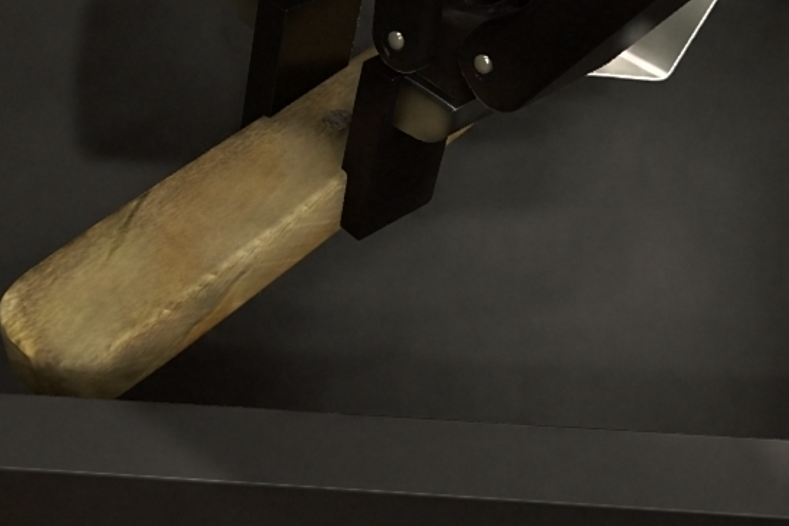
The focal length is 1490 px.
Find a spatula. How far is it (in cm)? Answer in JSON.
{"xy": [113, 311], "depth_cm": 24.9}
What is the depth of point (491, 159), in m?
0.333
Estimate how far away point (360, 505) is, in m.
0.199
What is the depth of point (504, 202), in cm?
32.4
